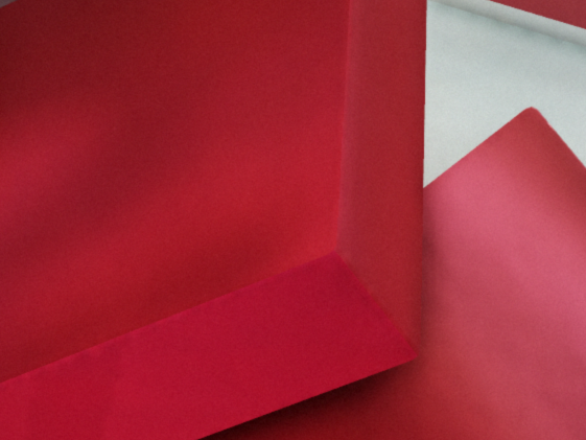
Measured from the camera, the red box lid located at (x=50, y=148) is 15.0 in away.
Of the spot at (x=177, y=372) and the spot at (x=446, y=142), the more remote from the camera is the spot at (x=446, y=142).
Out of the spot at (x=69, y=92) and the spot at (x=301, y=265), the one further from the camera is the spot at (x=69, y=92).
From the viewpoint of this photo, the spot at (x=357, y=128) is 13.8 in away.
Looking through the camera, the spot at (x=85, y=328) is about 13.6 in away.
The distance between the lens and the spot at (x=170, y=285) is 13.5 in.
